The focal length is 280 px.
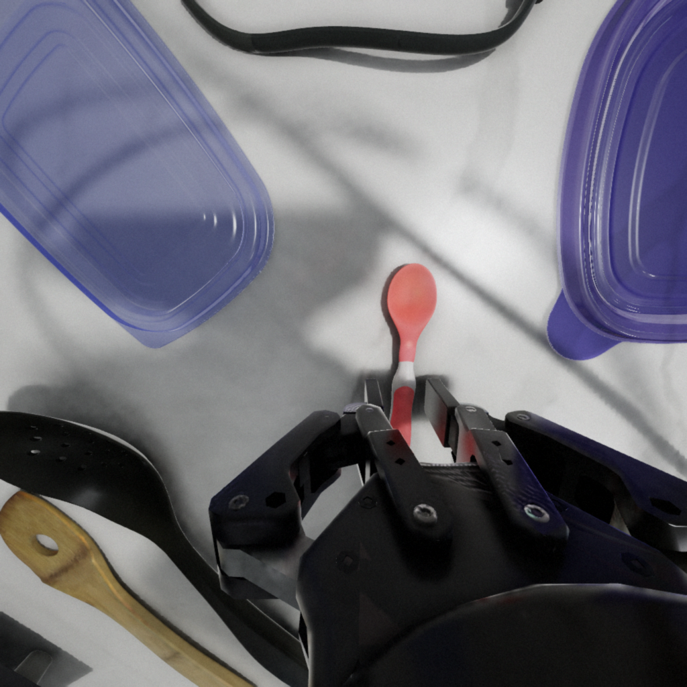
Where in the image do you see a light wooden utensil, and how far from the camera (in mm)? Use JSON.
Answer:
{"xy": [68, 576], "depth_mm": 211}

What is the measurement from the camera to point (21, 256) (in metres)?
0.151

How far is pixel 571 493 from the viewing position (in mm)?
95

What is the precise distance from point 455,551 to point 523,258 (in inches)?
5.53

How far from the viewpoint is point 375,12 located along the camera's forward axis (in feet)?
0.385

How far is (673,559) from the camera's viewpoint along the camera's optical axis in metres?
0.066

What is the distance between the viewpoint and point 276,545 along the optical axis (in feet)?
0.229

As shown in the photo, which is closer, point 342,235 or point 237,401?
point 342,235

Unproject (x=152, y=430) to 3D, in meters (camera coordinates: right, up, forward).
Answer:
(-0.124, -0.056, 0.181)

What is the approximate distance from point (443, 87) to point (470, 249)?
2.82 inches

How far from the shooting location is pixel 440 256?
0.145 m

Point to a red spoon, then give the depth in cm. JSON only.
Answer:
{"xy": [407, 304], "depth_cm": 14.9}

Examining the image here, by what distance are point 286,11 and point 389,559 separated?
199 millimetres

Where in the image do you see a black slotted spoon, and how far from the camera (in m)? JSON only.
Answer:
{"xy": [118, 486], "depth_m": 0.190}

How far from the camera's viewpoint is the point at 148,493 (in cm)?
18.9

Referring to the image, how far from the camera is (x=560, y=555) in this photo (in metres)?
0.061

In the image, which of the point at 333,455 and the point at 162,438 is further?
the point at 162,438

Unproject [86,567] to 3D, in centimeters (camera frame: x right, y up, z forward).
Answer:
(-19.1, -16.6, 20.7)

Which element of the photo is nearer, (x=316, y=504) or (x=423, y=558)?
(x=423, y=558)

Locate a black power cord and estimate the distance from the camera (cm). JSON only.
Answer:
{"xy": [303, 35], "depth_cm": 11.2}

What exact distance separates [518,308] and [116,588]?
0.347 metres
